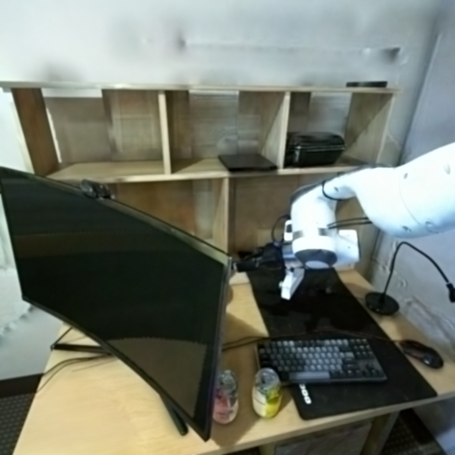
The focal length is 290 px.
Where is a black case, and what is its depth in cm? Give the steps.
Location: (314, 144)
Opposite edges: (314, 131), (314, 166)
Size in the image = 166 - 131 = 35 px
Physical size ≈ 13.4 cm
Depth = focal length × physical size / size in the image = 290 × 13.4 / 35 = 111.0 cm
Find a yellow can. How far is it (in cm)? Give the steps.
Location: (270, 384)
Opposite edges: (265, 417), (270, 369)
Size in the image = √((270 - 265)² + (417 - 369)²) = 48 px
Physical size ≈ 12.1 cm
Depth = focal length × physical size / size in the image = 290 × 12.1 / 48 = 73.1 cm
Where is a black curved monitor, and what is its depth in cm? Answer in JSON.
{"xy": [60, 242], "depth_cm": 72.9}
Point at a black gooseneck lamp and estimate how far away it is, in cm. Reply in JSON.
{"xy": [391, 307], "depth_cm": 107.8}
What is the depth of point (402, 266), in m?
1.47
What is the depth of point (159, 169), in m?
1.01
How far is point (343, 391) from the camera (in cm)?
79.6
